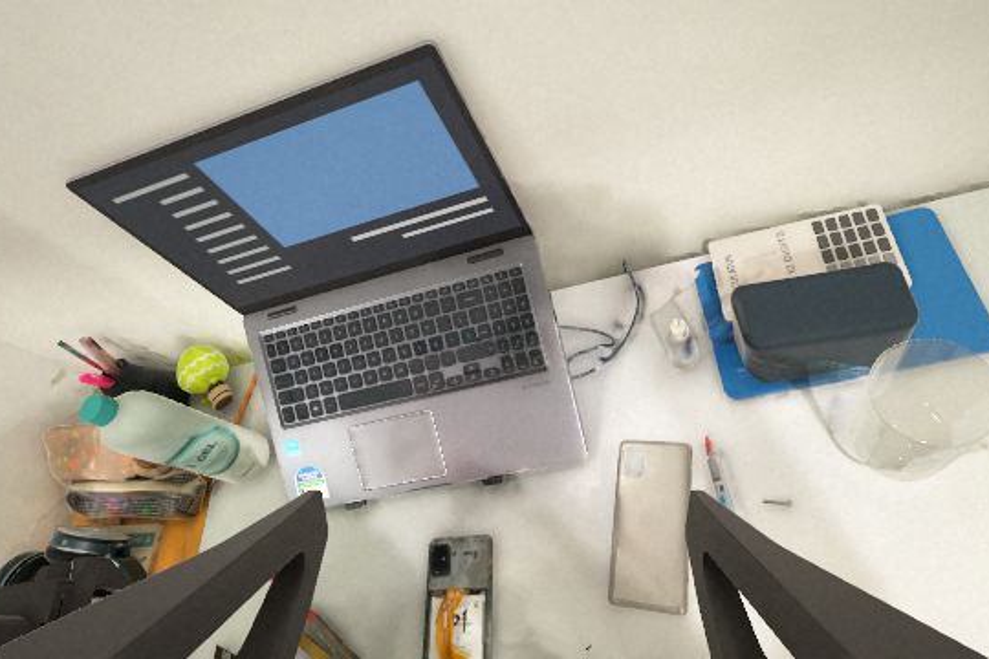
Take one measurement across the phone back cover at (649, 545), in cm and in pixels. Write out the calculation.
Real size ≈ 15.5 cm
Endpoints: (647, 610), (654, 441)
Apparent size = √((654 − 647)² + (610 − 441)²) = 169 px
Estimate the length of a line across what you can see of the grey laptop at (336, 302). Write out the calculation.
Real size ≈ 41.0 cm
Endpoints: (259, 104), (410, 492)
Apparent size = √((410 − 259)² + (492 − 104)²) = 416 px
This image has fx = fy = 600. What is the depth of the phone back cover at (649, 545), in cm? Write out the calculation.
Distance from the camera = focal length × real size ÷ apparent size = 600 × 15.5 ÷ 169 = 55.0 cm
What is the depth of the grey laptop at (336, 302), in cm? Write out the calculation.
Distance from the camera = focal length × real size ÷ apparent size = 600 × 41.0 ÷ 416 = 59.1 cm
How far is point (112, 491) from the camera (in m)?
0.750
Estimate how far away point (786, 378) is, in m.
0.576
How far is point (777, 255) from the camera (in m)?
0.627
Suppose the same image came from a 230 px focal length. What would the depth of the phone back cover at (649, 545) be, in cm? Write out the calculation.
Distance from the camera = focal length × real size ÷ apparent size = 230 × 15.5 ÷ 169 = 21.1 cm
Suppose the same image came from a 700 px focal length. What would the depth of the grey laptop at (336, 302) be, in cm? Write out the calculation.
Distance from the camera = focal length × real size ÷ apparent size = 700 × 41.0 ÷ 416 = 69.0 cm
